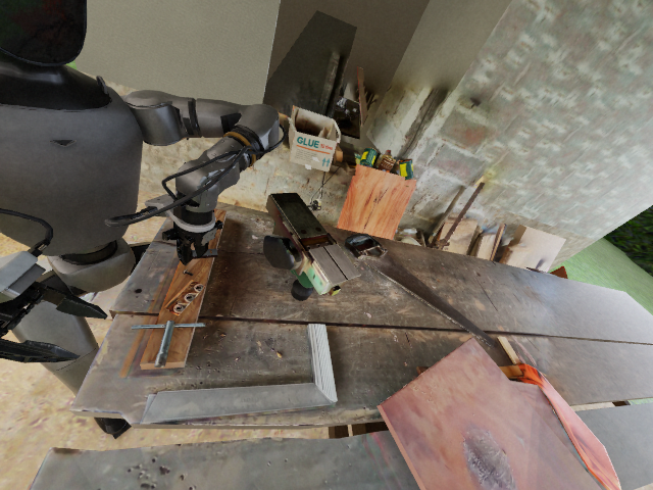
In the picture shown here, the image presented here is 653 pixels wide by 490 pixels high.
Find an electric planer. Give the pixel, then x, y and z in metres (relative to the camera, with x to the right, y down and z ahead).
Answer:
[324, 271], at (-0.003, 0.050, 0.456)

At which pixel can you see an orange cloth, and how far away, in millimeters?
(590, 455), 507 millimeters

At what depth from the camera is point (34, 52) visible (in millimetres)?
262

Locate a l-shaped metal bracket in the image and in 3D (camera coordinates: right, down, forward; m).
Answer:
(280, 397), at (-0.082, 0.270, 0.421)

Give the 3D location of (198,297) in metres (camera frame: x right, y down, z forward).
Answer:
(-0.253, 0.104, 0.470)

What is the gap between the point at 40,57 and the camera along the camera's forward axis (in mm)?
267

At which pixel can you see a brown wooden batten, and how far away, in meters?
(198, 264), 0.519 meters

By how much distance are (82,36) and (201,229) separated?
0.26m

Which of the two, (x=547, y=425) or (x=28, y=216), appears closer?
(x=28, y=216)

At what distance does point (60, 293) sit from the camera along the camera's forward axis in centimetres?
31.0

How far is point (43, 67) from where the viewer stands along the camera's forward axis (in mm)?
296

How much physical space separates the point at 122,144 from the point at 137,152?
0.03m

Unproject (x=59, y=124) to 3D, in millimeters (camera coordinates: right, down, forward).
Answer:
(-354, -160, 315)

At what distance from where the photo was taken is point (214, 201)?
0.38 m

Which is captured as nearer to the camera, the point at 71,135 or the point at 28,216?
the point at 28,216

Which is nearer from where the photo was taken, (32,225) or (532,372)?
(32,225)

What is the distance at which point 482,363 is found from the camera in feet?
1.86

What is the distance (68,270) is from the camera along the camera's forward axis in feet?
1.63

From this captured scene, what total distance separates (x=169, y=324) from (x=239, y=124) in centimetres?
36.4

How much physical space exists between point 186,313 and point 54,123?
33.0 centimetres

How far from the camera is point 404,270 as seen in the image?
2.631 ft

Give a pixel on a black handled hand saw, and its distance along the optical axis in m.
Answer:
[385, 265], 0.777 m

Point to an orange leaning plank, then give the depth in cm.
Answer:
(366, 213), 176.0 cm
